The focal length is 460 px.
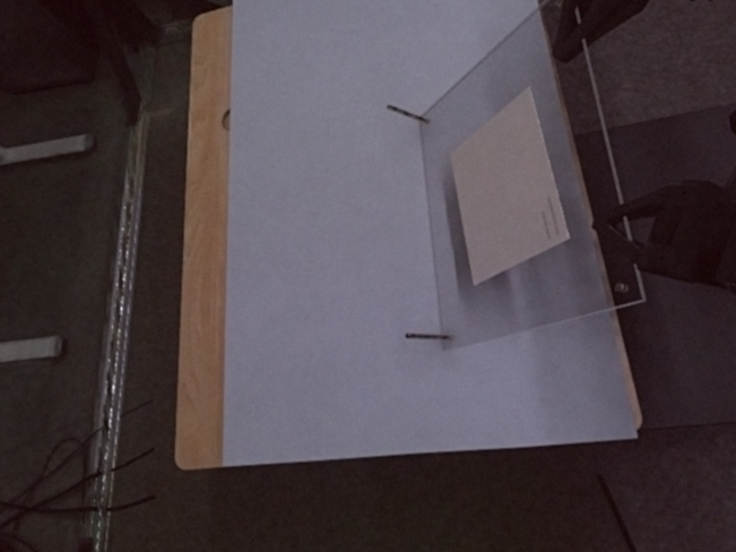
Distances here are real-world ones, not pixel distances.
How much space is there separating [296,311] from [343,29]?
18.80 inches

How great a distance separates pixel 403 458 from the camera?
3.645ft

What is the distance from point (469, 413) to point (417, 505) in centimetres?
64.4

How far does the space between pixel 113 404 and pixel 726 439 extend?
1522 mm

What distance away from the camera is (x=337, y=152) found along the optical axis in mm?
709

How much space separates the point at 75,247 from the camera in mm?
1573

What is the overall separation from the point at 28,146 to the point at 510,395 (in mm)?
1944

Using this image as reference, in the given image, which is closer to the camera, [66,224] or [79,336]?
[79,336]

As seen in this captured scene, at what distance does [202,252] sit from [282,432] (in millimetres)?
314

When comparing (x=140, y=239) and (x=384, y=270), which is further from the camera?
(x=140, y=239)

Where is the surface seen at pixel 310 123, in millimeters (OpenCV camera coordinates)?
(-90, -237, 738)

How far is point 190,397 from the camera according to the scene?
665 mm

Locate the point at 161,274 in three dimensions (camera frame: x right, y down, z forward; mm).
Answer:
(-642, -3, 1454)

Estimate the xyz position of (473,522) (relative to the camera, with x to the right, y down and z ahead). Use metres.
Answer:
(0.240, 0.561, 1.032)

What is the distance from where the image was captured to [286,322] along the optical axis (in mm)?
643

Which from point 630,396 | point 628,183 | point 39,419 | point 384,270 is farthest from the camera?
point 39,419

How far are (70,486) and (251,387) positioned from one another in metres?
1.063

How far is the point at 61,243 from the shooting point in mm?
1593

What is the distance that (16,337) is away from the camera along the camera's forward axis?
151.8cm

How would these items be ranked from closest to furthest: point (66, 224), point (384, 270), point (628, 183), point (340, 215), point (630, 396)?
point (630, 396) → point (384, 270) → point (340, 215) → point (628, 183) → point (66, 224)

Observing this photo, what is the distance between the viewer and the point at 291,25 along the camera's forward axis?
0.812 meters

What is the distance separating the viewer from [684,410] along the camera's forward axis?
0.785 m

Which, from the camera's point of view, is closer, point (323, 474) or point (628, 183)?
point (628, 183)
